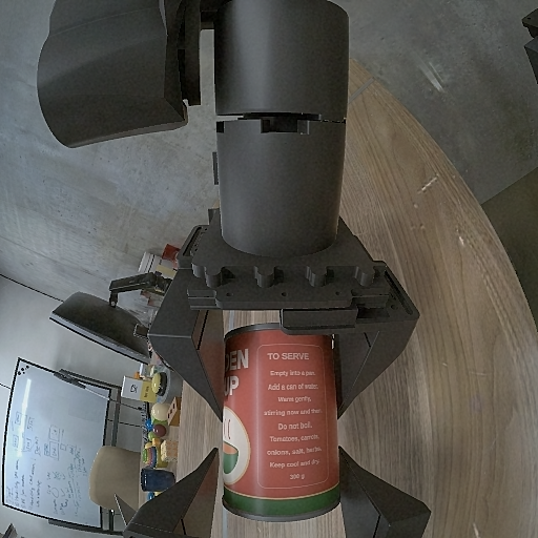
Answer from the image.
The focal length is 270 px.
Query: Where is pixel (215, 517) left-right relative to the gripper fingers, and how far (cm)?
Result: left 10.3 cm
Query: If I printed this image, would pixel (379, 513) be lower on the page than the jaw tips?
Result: yes
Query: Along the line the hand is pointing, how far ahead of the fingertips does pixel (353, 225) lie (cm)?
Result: 18.2 cm
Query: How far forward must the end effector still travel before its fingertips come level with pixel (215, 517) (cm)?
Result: 24.6 cm
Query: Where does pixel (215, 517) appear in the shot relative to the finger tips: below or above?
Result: below
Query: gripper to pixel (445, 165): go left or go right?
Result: right
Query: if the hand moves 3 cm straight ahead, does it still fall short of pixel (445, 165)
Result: yes
